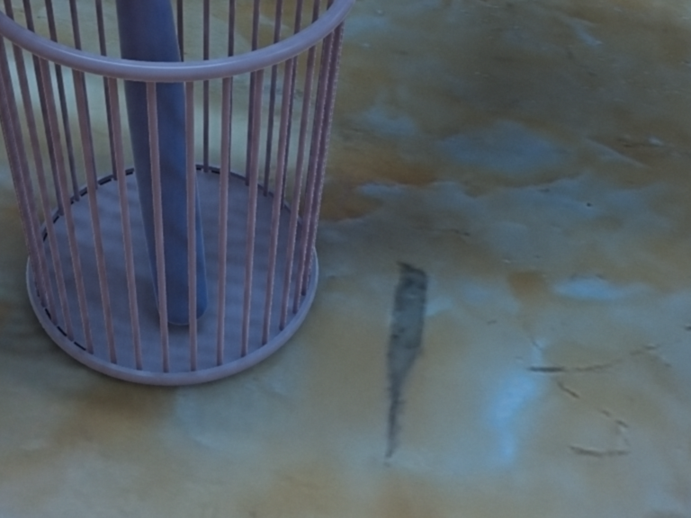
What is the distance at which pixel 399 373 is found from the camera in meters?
0.255

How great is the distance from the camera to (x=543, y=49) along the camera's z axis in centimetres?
35.4

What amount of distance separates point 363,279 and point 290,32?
11.2cm

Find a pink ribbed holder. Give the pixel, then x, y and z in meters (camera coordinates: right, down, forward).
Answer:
(270, 283), at (-0.018, 0.006, 0.234)

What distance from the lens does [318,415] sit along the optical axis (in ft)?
0.802

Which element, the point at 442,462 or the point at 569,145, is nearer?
the point at 442,462

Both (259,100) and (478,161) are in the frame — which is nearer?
(259,100)

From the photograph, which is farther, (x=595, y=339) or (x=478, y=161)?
(x=478, y=161)

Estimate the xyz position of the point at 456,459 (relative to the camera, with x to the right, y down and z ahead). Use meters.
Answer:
(0.027, 0.049, 0.241)

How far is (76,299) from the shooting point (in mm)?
256

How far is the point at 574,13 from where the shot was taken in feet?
1.216

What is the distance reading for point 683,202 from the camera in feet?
1.014

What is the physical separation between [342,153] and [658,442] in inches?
5.00

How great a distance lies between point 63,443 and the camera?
23.2 cm

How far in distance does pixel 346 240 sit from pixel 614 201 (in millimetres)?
87

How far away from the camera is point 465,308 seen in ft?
0.892

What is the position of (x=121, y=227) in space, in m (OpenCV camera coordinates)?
(-0.062, -0.009, 0.274)

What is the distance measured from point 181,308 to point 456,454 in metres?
0.077
